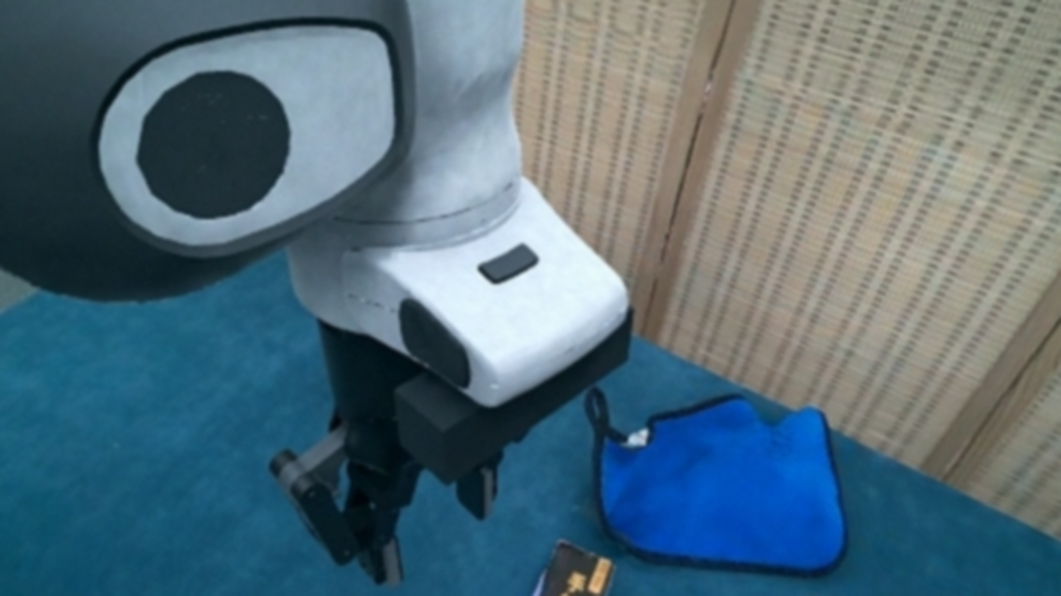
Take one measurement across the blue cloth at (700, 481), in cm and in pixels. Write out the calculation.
True size ≈ 22.3 cm
Edge pixels: (593, 475), (841, 490)
Apparent size = √((841 - 593)² + (490 - 475)²) = 248 px
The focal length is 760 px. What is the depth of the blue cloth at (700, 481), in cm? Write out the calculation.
Distance = focal length × true size / apparent size = 760 × 22.3 / 248 = 68.3 cm
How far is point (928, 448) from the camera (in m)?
1.099
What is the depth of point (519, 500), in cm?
67.0
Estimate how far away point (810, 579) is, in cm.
63.7
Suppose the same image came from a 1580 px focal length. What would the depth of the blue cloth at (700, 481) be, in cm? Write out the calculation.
Distance = focal length × true size / apparent size = 1580 × 22.3 / 248 = 142.1 cm
